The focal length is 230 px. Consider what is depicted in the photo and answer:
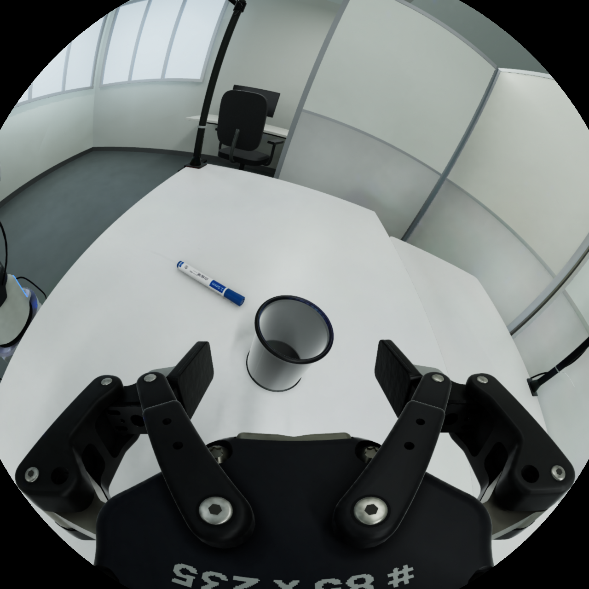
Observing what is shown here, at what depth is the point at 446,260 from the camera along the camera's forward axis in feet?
3.755

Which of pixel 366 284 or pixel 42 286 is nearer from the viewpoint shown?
pixel 366 284

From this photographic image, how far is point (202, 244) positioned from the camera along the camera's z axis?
0.451 metres

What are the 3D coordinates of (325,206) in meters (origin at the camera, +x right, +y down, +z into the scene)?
(0.109, -0.314, 0.784)

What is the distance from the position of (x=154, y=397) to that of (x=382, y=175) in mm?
1527

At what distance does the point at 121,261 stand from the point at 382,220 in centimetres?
151.4

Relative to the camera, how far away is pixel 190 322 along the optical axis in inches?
12.74

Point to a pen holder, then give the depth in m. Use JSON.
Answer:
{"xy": [297, 331], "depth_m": 0.321}

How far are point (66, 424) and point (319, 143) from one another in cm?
144.5

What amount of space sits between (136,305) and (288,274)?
0.291 m

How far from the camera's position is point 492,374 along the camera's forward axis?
455 mm

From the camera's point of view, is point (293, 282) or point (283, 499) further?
point (293, 282)

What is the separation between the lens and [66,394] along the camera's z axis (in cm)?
17.7

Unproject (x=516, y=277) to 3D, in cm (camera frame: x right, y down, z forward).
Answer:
(96.6, -7.5, 68.2)

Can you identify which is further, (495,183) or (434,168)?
(434,168)

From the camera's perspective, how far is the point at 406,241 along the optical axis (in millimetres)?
1556

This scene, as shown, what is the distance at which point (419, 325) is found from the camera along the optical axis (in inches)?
19.16

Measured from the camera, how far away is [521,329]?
0.629 metres
